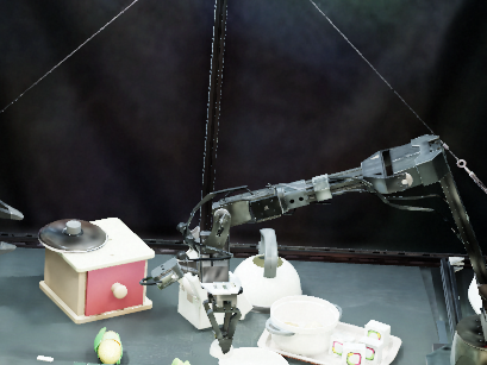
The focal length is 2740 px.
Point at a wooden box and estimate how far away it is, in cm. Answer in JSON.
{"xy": [76, 278], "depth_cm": 468.6}
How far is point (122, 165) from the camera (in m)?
4.899
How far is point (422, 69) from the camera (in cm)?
480.5
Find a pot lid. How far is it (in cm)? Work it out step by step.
Location: (58, 234)
Opposite edges: (38, 236), (108, 236)
Span in pixels = 108 - 38 = 70 px
Real span: about 12.1 cm
Distance = focal length * real span / span in pixels = 2740 * 12.1 / 70 = 473.6 cm
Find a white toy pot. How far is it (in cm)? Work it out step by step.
Location: (291, 343)
Opposite edges: (270, 311), (330, 335)
Span in pixels = sqrt((330 - 270)^2 + (335 - 311)^2) = 65 px
Real span: about 11.3 cm
Distance = focal length * real span / span in pixels = 2740 * 11.3 / 65 = 476.3 cm
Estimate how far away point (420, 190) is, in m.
4.912
